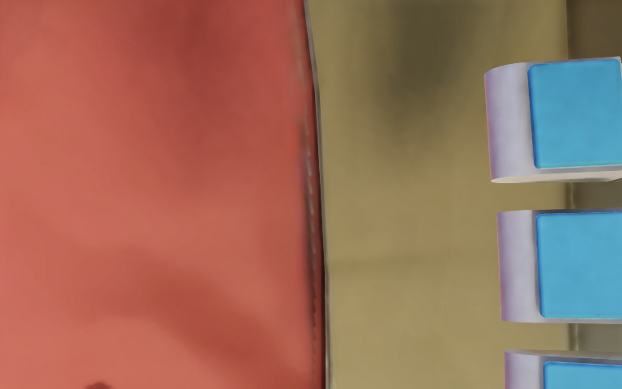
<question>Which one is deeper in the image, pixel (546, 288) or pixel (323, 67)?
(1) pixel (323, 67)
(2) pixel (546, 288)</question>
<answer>1</answer>
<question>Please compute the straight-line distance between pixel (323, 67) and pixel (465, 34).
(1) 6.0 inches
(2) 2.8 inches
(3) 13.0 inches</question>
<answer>2</answer>
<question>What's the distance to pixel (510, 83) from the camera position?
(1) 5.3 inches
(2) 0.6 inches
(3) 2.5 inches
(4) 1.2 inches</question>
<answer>1</answer>
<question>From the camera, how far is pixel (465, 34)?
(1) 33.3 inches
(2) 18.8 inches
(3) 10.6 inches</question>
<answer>3</answer>
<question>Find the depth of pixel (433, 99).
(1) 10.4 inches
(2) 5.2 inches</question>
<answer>1</answer>
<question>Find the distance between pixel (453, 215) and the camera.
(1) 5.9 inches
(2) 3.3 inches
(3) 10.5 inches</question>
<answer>3</answer>
